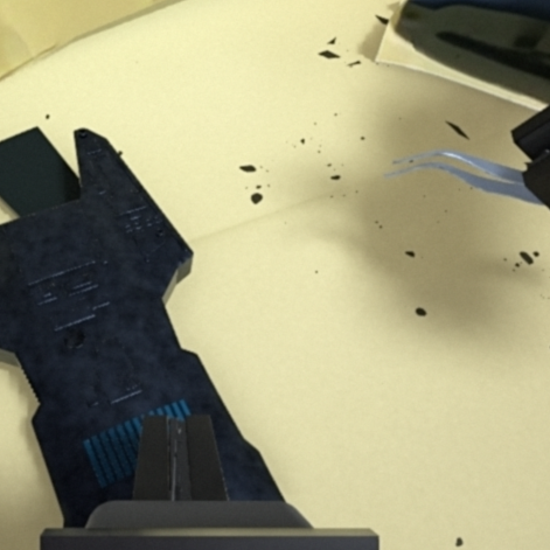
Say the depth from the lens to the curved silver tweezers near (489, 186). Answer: 22.5cm.
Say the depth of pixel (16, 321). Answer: 18.8cm.
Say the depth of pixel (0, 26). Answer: 33.8cm.
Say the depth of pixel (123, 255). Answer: 21.5cm.
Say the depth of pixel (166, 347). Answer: 19.7cm.
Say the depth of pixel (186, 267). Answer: 22.8cm.
